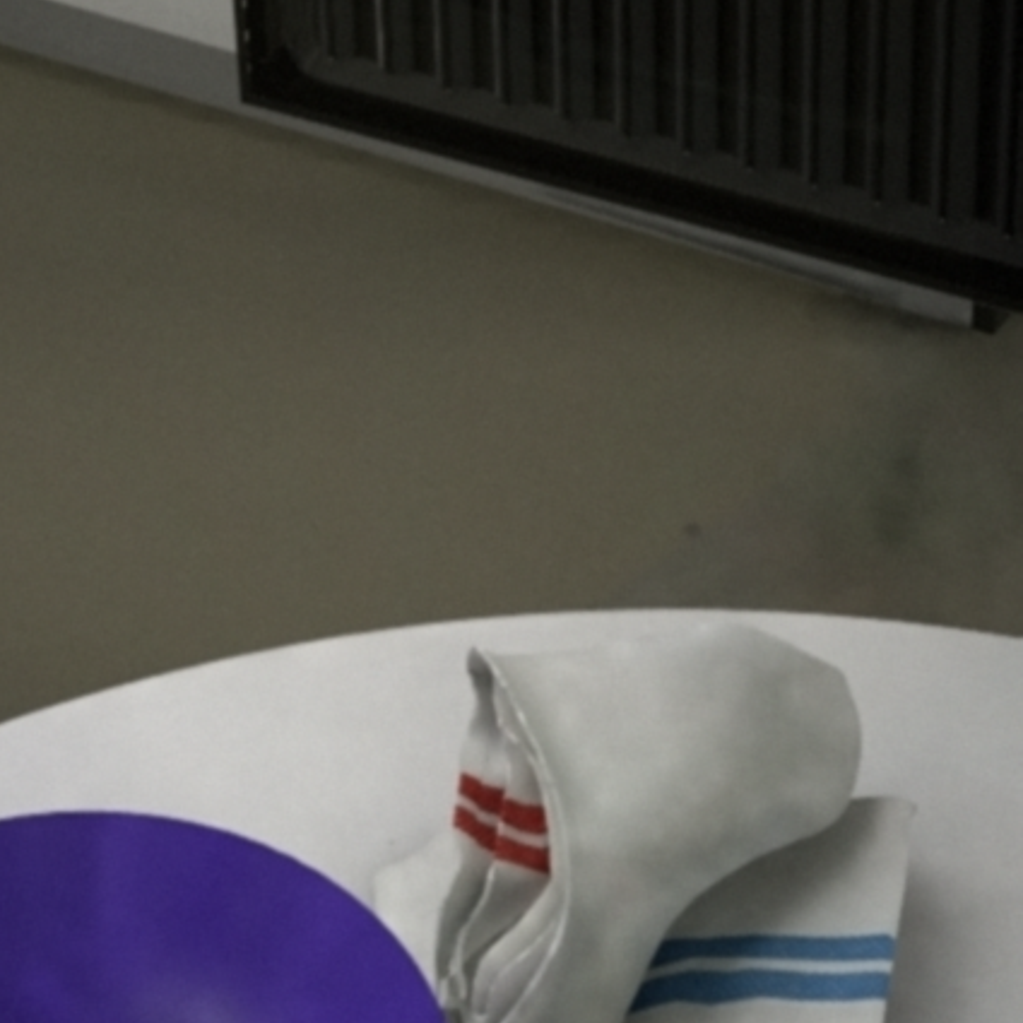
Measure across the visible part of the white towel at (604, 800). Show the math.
Physical span ~ 15.3 cm
Edges: (448, 1008), (737, 623)
Span in pixels = sqrt((737 - 448)**2 + (1008 - 623)**2) = 481 px
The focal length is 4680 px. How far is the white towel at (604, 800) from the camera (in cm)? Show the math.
Depth = focal length * physical span / span in pixels = 4680 * 15.3 / 481 = 148.9 cm
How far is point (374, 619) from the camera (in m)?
2.78
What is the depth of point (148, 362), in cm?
299.5
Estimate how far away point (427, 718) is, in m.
1.58
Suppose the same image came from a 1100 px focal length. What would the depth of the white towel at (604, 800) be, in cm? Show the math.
Depth = focal length * physical span / span in pixels = 1100 * 15.3 / 481 = 35.0 cm
